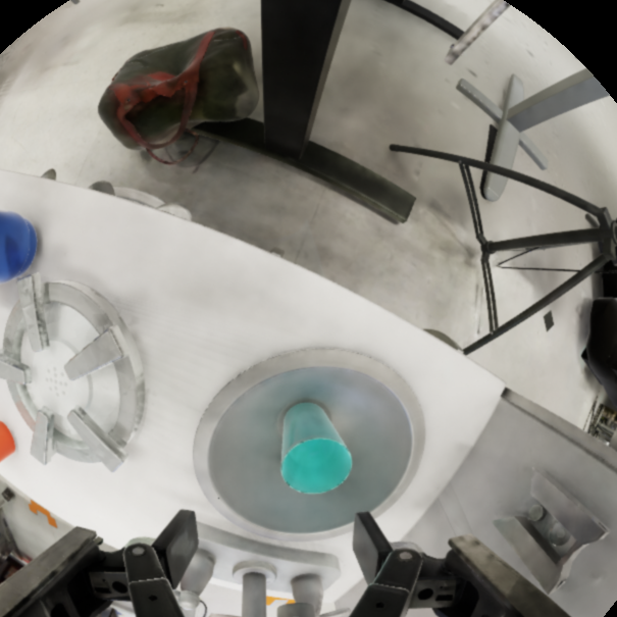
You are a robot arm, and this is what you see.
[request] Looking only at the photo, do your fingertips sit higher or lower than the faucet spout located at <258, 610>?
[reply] higher
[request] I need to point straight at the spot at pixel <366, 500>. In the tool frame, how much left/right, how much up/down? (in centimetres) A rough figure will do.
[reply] right 7cm / down 3cm
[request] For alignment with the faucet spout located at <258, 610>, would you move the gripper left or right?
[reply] left
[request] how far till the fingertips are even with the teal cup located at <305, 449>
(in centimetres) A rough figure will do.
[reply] 11cm
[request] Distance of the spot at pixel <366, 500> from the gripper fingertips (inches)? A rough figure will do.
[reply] 5in
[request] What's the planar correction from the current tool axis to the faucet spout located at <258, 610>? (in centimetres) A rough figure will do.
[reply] left 1cm / down 10cm
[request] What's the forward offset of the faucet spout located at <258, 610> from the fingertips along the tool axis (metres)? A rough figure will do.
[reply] 0.03m
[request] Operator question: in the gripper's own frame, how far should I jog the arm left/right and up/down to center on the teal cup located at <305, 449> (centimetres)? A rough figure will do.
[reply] right 2cm / up 1cm
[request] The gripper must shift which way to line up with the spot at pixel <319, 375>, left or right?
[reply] right
